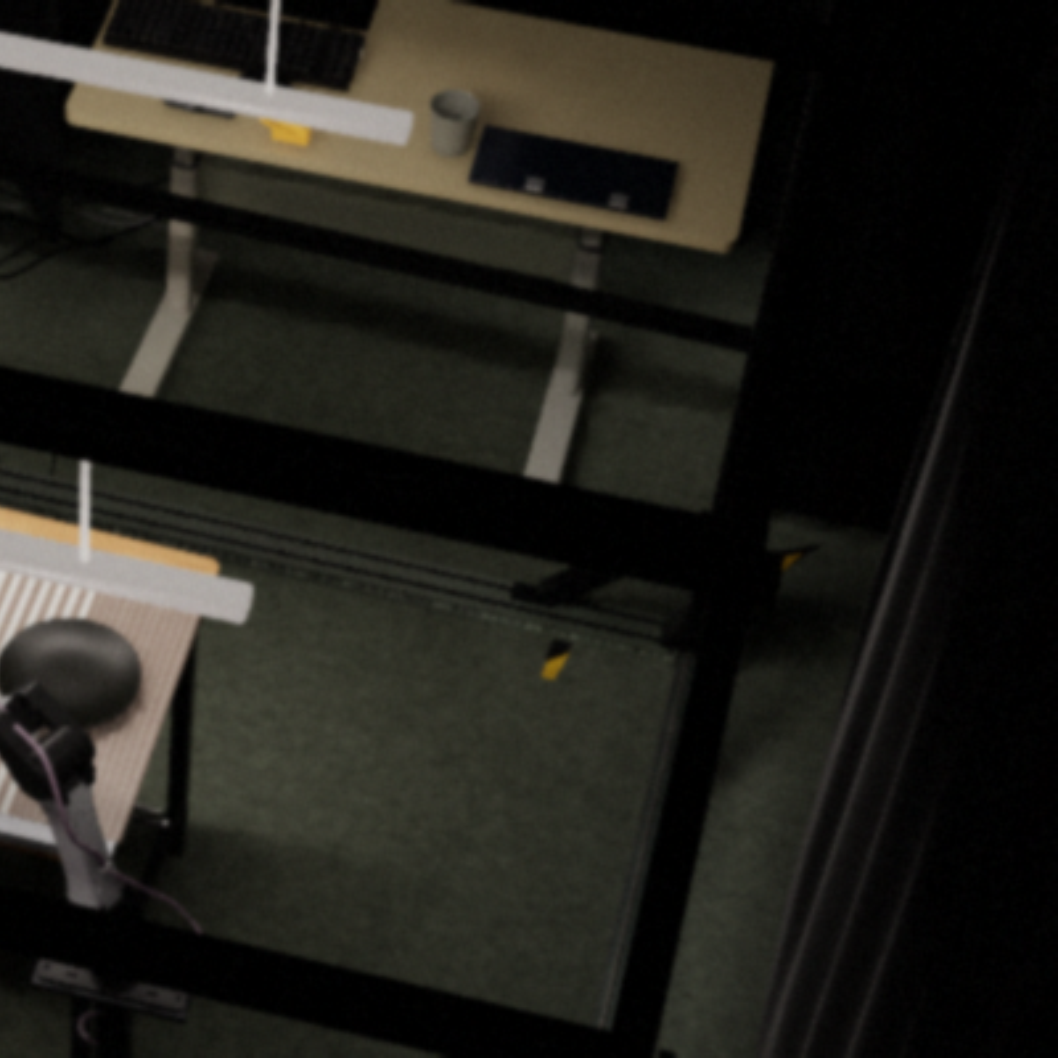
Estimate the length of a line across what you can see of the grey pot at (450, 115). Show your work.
Physical size: about 11.6 cm
Opposite edges: (456, 89), (456, 158)
Size in pixels = 158 - 89 = 69 px
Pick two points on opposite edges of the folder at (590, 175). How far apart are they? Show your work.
Physical size: about 33.1 cm
Opposite edges: (476, 153), (671, 191)
Size in pixels = sqrt((671 - 476)^2 + (191 - 153)^2) = 199 px
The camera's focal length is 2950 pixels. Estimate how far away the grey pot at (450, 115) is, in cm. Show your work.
Depth = focal length * physical size / size in pixels = 2950 * 11.6 / 69 = 495.9 cm
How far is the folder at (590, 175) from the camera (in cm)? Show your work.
Depth = focal length * physical size / size in pixels = 2950 * 33.1 / 199 = 490.7 cm
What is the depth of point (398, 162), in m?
4.954
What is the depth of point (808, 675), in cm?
524.2
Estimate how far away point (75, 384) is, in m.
3.027
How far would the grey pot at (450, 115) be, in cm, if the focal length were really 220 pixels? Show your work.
Depth = focal length * physical size / size in pixels = 220 * 11.6 / 69 = 37.0 cm
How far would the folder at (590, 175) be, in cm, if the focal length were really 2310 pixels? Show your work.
Depth = focal length * physical size / size in pixels = 2310 * 33.1 / 199 = 384.2 cm
